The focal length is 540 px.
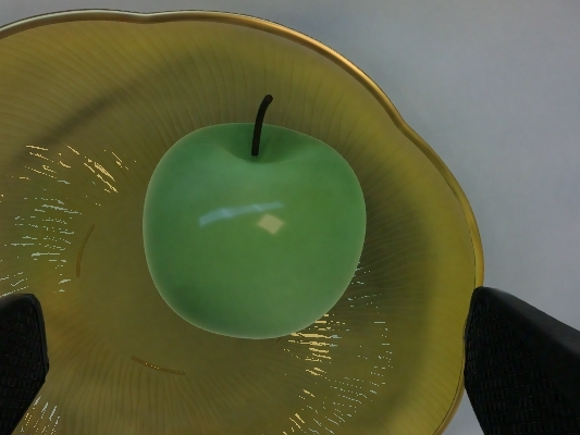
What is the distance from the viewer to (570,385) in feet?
0.275

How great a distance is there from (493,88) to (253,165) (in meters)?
0.116

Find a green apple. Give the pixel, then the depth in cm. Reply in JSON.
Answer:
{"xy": [271, 194], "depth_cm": 15.5}

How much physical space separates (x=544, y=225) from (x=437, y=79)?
8.5cm

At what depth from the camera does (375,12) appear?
0.207 meters

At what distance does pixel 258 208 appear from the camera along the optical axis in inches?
6.05

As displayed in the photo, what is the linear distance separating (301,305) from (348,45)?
10.6 cm

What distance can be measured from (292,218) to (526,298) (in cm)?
15.8

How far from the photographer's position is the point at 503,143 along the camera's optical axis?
0.228 metres

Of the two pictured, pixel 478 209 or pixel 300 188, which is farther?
pixel 478 209

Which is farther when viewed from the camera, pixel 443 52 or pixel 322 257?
pixel 443 52

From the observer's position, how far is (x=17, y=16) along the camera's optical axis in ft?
0.679

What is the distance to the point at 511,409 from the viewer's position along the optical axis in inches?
4.15

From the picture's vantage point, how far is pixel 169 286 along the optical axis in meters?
0.169

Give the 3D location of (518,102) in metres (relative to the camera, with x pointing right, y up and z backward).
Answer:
(0.093, 0.047, -0.221)

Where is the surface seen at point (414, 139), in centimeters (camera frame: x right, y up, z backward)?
(4.3, 2.7, -18.9)

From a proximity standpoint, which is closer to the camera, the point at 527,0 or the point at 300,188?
the point at 300,188

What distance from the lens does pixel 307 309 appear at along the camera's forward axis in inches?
6.65
